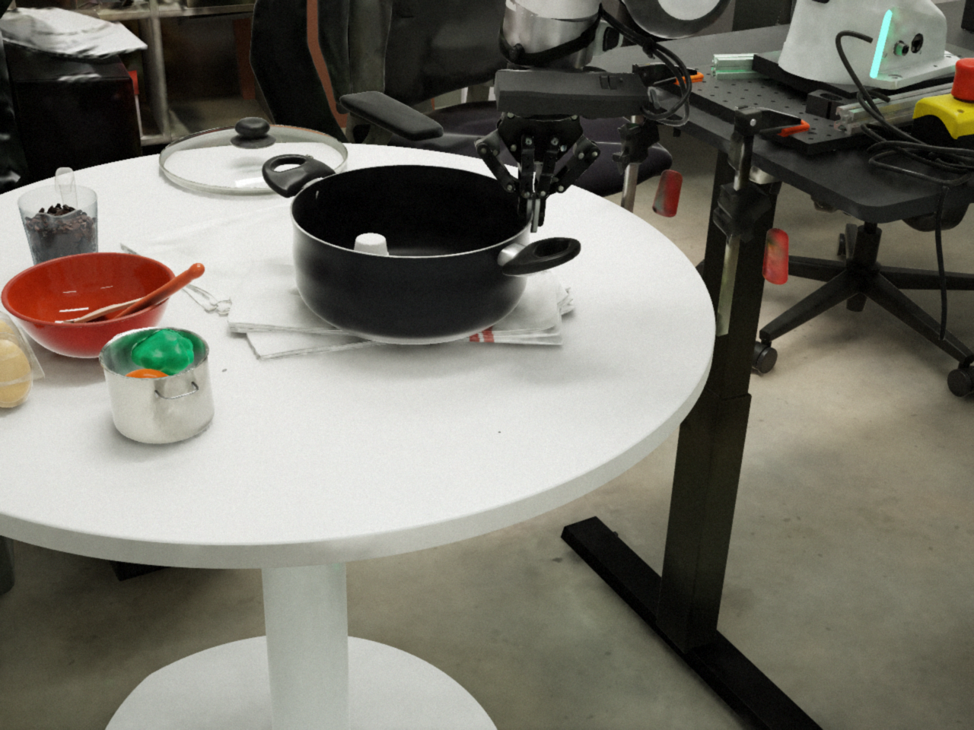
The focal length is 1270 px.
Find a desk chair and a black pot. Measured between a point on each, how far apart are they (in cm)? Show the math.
Desk chair: at (886, 282), depth: about 274.0 cm
Black pot: at (427, 283), depth: about 117.7 cm
Gap across the image: about 92.5 cm
Depth gap = 274.0 - 117.7 = 156.3 cm
Distance = sqrt(gap across the image^2 + depth gap^2) = sqrt(92.5^2 + 156.3^2) = 181.6 cm
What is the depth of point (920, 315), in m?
2.639
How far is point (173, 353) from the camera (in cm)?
109.0
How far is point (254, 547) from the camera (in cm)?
97.0
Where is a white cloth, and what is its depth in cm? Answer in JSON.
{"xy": [301, 345], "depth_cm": 122.9}
